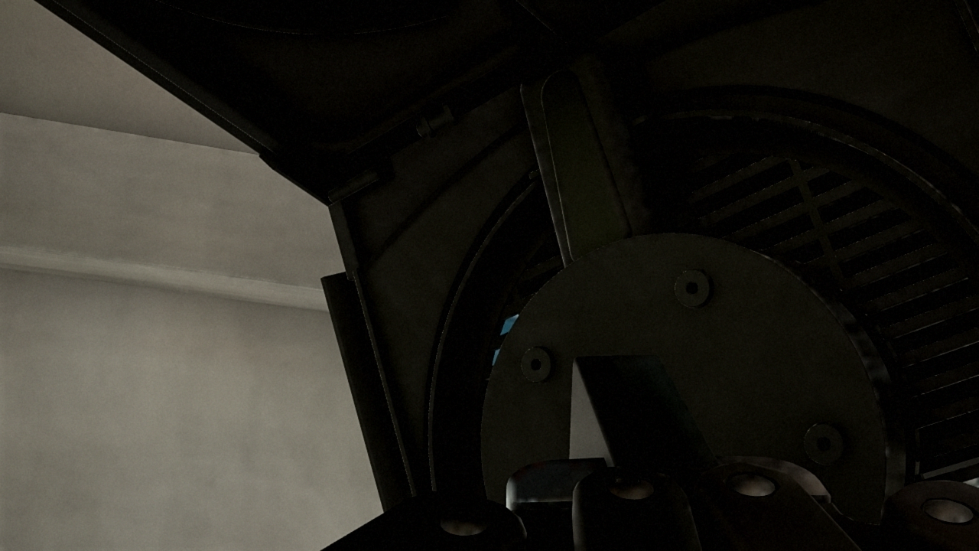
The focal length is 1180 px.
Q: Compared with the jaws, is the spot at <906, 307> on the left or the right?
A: Right, no doubt.
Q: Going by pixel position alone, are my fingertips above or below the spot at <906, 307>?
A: The fingertips appear below the spot at <906, 307> in the photo.
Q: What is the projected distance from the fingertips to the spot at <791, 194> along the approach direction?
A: The spot at <791, 194>: 13.8 cm.
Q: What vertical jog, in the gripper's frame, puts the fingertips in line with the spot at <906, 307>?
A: It's 2.0 cm down in the gripper's frame.
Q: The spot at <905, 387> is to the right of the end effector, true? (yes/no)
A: yes
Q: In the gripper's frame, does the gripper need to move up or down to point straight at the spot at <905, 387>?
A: Move down.
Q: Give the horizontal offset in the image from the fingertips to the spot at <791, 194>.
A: 7.1 cm right, roughly.
